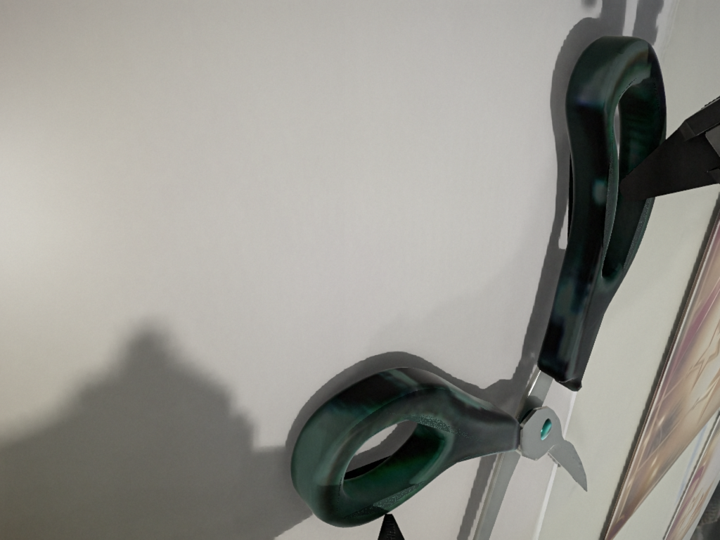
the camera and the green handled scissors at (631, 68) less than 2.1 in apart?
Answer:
no
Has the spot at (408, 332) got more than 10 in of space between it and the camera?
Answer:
no
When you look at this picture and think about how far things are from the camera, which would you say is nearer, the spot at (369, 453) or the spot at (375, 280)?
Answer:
The spot at (375, 280), I think.
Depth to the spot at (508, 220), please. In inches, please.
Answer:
About 5.9 in from the camera.
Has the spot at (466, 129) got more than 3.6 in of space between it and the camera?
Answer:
yes
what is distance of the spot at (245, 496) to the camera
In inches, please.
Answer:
The camera is 4.6 in from the spot at (245, 496).
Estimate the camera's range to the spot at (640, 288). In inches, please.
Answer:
I'd estimate 10.2 in.
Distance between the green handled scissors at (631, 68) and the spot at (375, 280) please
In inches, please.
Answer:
Looks like 3.3 in.
